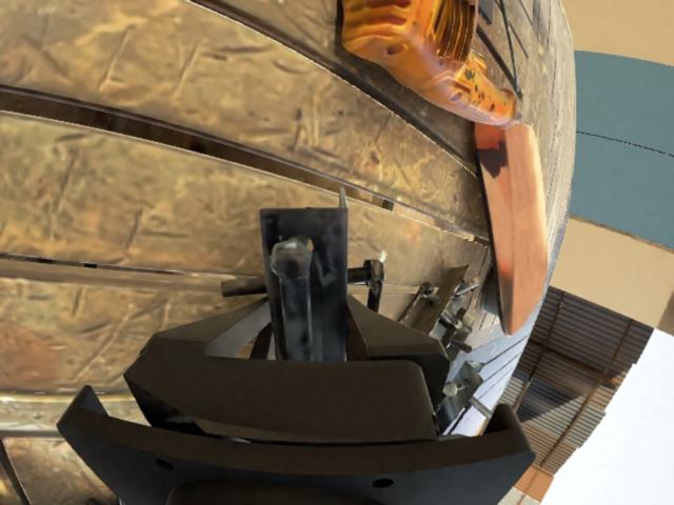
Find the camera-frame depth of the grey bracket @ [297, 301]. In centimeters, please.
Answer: about 11.1 cm
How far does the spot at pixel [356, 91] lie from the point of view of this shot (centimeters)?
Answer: about 16.6 cm
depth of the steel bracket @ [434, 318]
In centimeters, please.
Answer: about 26.4 cm
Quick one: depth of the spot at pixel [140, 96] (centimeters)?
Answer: about 9.8 cm
